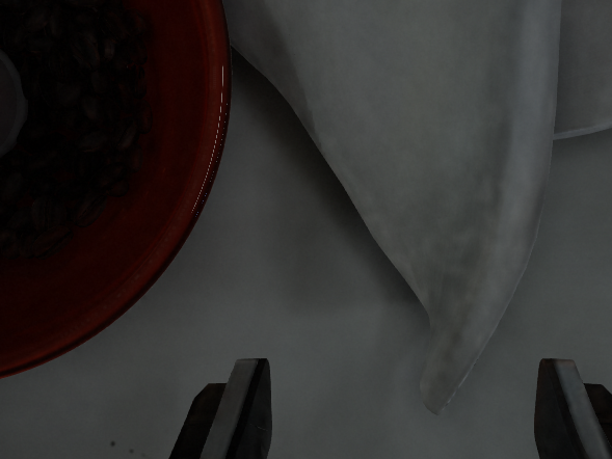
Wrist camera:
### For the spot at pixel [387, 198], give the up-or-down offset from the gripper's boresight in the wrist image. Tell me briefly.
Should be 1.8 cm up.

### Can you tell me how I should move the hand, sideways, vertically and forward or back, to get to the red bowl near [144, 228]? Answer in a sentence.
You'd move 7.8 cm left, 0.6 cm up and 7.1 cm forward.

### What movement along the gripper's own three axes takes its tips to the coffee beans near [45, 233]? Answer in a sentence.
Move the gripper 11.2 cm left, 0.1 cm up and 8.0 cm forward.

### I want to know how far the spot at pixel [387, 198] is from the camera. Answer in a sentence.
The camera is 23.2 cm from the spot at pixel [387, 198].

